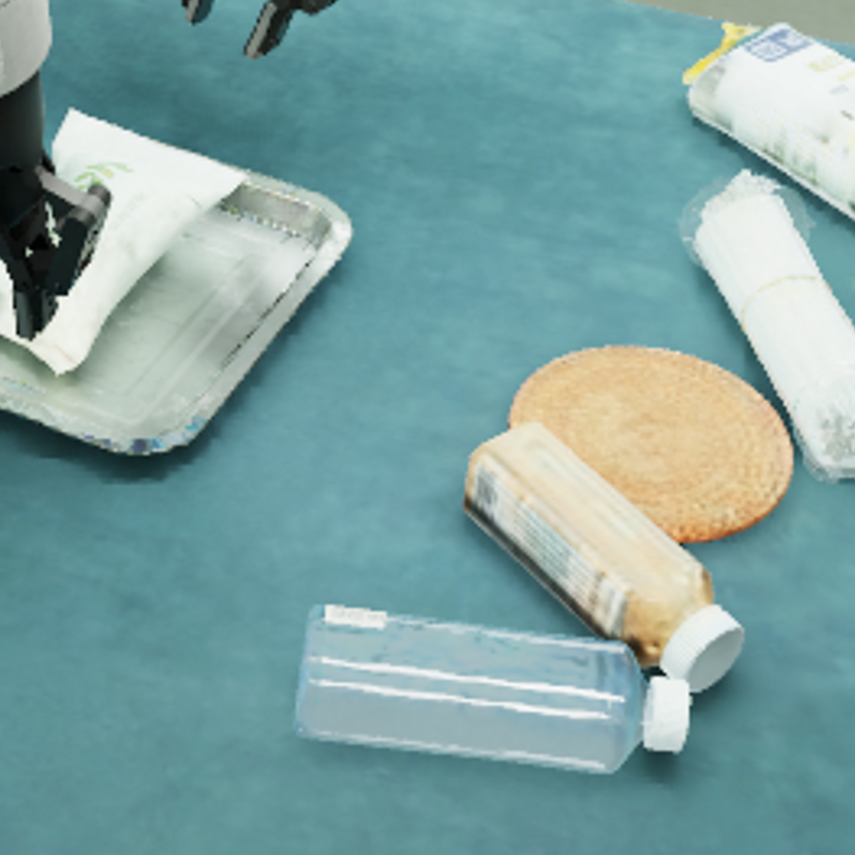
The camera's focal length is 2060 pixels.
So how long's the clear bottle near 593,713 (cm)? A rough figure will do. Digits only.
16
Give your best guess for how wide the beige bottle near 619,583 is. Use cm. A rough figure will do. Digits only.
6
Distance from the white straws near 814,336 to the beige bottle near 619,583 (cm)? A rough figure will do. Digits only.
23
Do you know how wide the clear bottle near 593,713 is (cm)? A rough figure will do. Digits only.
6
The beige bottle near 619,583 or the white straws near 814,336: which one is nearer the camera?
beige bottle
